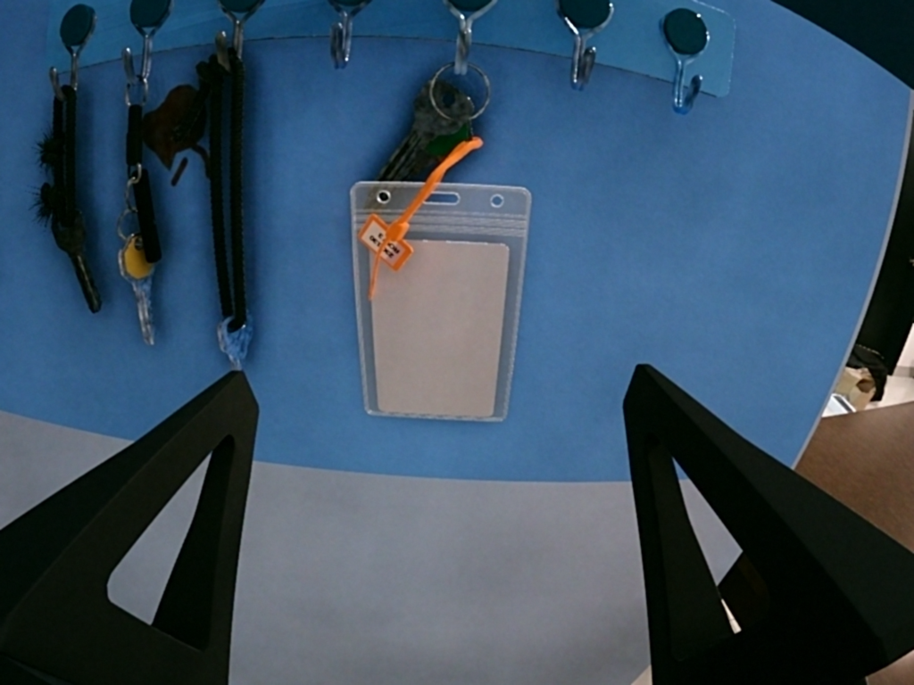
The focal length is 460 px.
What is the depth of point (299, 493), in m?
0.243
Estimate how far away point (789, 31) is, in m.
0.140
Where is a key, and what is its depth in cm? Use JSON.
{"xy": [137, 261], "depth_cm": 16.6}
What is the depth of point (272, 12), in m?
0.137
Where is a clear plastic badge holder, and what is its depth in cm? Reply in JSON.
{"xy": [470, 269], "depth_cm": 17.9}
